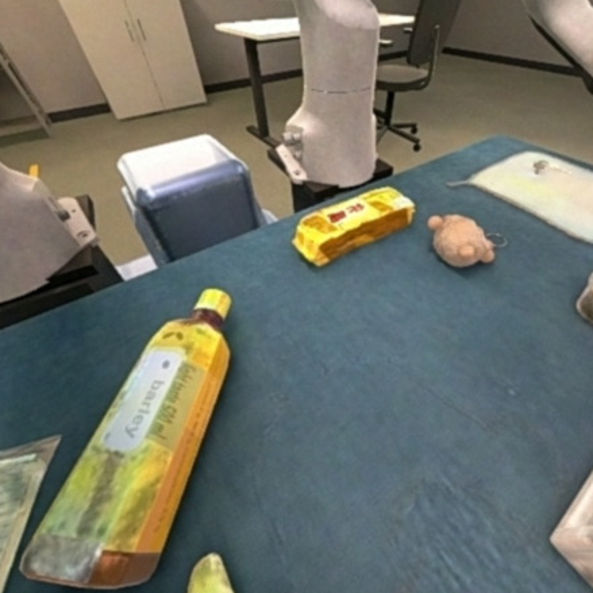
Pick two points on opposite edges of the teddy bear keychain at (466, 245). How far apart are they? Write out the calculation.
Real size ≈ 9.2 cm
Edge pixels: (428, 224), (492, 259)
Apparent size = √((492 − 428)² + (259 − 224)²) = 73 px
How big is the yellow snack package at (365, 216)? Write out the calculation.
Real size ≈ 17.3 cm
Edge pixels: (297, 248), (407, 198)
Apparent size = √((407 − 297)² + (248 − 198)²) = 121 px
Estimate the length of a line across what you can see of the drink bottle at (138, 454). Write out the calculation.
Real size ≈ 7.1 cm
Edge pixels: (96, 429), (186, 483)
Apparent size = √((186 − 96)² + (483 − 429)²) = 105 px
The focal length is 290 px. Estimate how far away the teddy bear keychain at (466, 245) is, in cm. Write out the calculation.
Depth = focal length × real size ÷ apparent size = 290 × 9.2 ÷ 73 = 36.5 cm
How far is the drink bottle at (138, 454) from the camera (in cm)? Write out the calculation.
Depth = focal length × real size ÷ apparent size = 290 × 7.1 ÷ 105 = 19.6 cm
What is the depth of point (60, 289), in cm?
36.2
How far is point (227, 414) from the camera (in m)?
0.255
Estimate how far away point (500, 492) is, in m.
0.214
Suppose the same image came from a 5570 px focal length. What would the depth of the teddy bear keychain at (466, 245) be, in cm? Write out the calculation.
Depth = focal length × real size ÷ apparent size = 5570 × 9.2 ÷ 73 = 702.0 cm
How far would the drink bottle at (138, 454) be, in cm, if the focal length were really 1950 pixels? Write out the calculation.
Depth = focal length × real size ÷ apparent size = 1950 × 7.1 ÷ 105 = 131.9 cm
